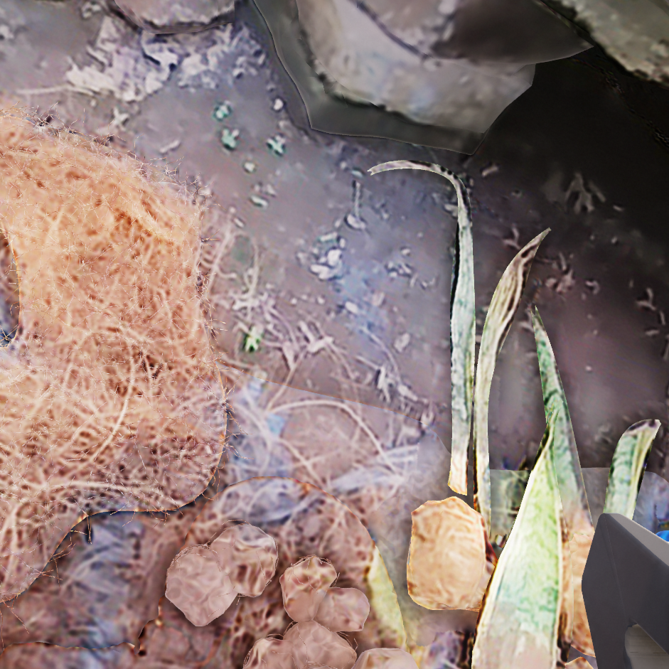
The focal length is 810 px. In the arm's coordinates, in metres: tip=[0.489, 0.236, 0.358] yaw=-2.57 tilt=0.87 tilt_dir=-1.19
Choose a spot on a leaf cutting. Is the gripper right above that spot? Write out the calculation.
Leaf cutting: pixel (541, 620)
Going straight down, the gripper lands at: (122, 598)
Error right in the image ~ 0.244 m
Error up in the image ~ 0.000 m
Image right, in the arm's axes = (cos(yaw), sin(yaw)) = (cos(-2.57), sin(-2.57)) = (-0.841, -0.541)
Image up, in the arm's axes = (-sin(yaw), cos(yaw)) = (0.541, -0.841)
Move = error right * image right + error up * image up = 0.244 * (-0.841, -0.541) + 0.000 * (0.541, -0.841) = (-0.205, -0.132) m
Goal = tip + move = (0.489, 0.236) + (-0.205, -0.132) = (0.284, 0.104) m
Distance to move = sqrt((-0.205)**2 + (-0.132)**2) = 0.244 m
Lined up (within 0.02 m)? 0.244 >= 0.02, so no
